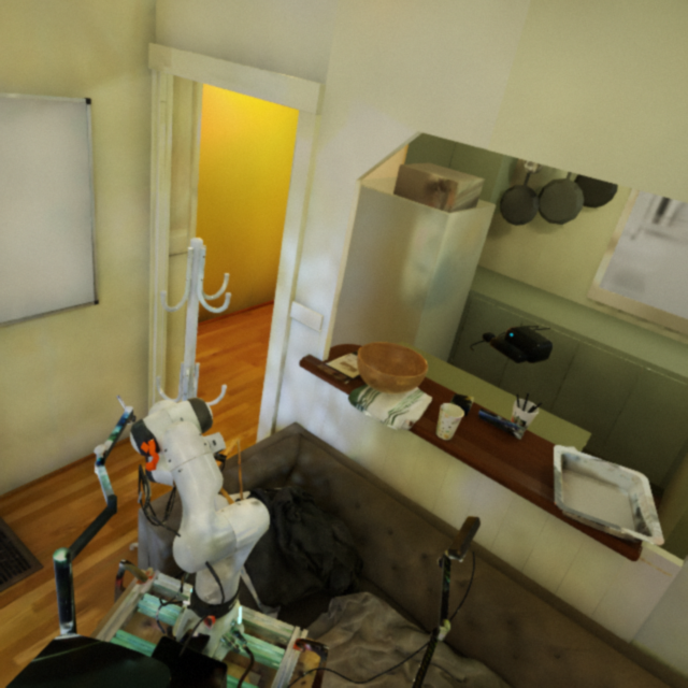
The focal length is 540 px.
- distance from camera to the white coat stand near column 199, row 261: 176 centimeters
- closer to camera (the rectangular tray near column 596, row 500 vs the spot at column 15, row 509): the rectangular tray near column 596, row 500
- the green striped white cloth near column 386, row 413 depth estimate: 202 centimeters
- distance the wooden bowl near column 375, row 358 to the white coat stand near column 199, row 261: 84 centimeters
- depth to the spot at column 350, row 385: 215 centimeters
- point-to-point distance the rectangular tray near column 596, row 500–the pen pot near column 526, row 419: 37 centimeters
